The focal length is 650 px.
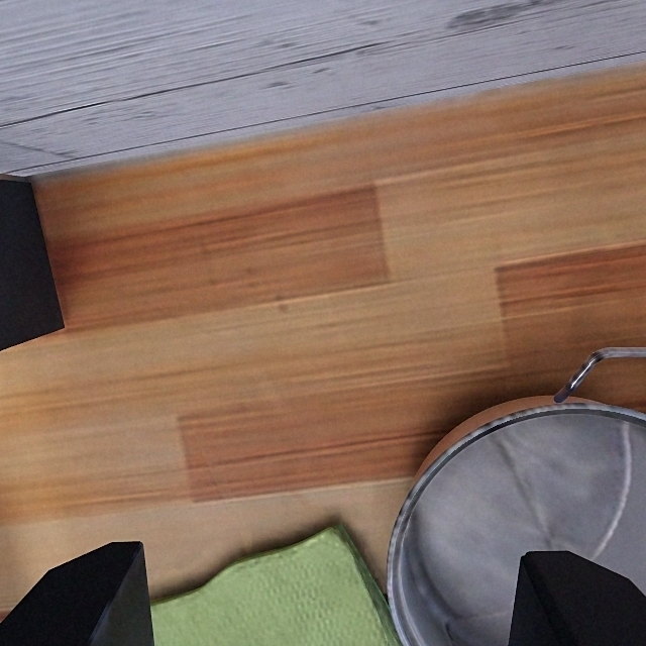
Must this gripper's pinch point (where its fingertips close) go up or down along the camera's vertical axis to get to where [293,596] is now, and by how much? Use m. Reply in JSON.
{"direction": "down", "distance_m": 0.045}

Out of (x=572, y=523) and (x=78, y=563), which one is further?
(x=572, y=523)

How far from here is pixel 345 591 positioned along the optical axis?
0.201 meters

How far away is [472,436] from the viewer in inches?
6.54

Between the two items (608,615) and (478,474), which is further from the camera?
(478,474)

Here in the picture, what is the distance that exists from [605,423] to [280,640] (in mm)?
121

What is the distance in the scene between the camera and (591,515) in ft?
0.642

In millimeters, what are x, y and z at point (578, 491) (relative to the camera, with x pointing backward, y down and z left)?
(-195, 51, -77)

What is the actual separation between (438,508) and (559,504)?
36 mm

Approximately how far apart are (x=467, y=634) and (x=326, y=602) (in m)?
0.046

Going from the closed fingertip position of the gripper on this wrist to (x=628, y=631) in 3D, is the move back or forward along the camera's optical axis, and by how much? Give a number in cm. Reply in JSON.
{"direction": "back", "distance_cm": 1.8}

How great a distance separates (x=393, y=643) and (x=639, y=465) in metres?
0.094

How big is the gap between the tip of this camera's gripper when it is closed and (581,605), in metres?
0.034

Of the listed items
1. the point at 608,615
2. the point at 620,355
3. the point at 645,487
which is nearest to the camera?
the point at 608,615

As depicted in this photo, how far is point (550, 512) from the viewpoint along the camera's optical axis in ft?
0.645

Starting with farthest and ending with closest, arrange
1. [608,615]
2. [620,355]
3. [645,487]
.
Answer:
[645,487] → [620,355] → [608,615]

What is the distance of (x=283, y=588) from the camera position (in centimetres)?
20.3

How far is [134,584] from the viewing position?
0.085 meters

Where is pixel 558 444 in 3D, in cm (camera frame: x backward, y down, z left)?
(-19.3, 3.6, -7.1)

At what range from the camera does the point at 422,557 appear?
20.3 centimetres

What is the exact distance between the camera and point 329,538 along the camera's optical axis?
199 millimetres

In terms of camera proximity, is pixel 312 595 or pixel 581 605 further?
pixel 312 595

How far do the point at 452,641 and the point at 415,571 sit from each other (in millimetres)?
23

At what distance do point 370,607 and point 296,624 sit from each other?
0.081ft

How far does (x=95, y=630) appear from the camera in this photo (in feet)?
0.238

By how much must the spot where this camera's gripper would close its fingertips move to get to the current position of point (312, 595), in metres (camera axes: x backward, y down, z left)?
(-0.110, 0.044, 0.004)

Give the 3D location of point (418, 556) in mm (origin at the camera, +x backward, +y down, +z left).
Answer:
(-203, 73, -30)
